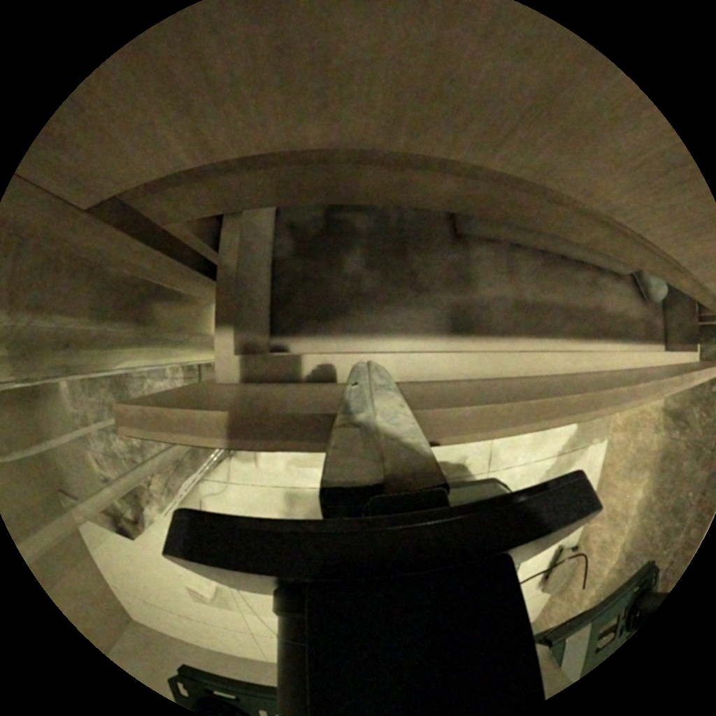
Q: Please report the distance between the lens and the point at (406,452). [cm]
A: 7.1 centimetres
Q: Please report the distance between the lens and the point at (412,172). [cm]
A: 11.3 centimetres
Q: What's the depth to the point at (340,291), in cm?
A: 32.8 centimetres
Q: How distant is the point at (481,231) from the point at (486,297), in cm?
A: 9.4 centimetres
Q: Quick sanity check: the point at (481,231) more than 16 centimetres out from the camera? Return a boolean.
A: true
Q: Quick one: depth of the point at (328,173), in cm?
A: 11.5 centimetres
